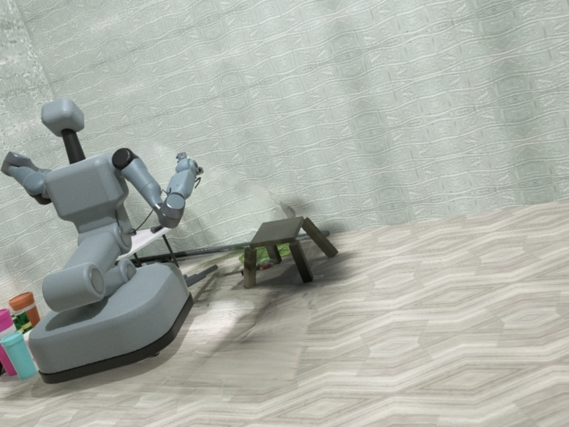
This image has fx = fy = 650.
[request] Camera distance of the low gray stool at pixel (273,237)? Answer in cm.
[reply] Maybe 287 cm.
[request] Depth-wise, the surface at (171,310) or the surface at (266,247): which comes first?
[reply] Pretty sure it's the surface at (171,310).
[request] What is the true 3D distance from the teal tumbler at pixel (24,370) to the surface at (108,206)? Answer in cm.
[reply] I'd say 81 cm.
[request] Checking: how far is the low gray stool at pixel (273,237) from the surface at (100,372)? Answer in cm.
[reply] 91 cm
[request] I want to know how far the teal tumbler at pixel (24,370) is from the camera. Answer in cm.
[reply] About 283 cm from the camera.
[request] Give me the direct distance from the surface at (266,247) to the surface at (40,193). Answer in cm.
[reply] I'd say 108 cm.
[request] What is the depth value of the surface at (100,372)? Answer in cm.
[reply] Looks like 249 cm.
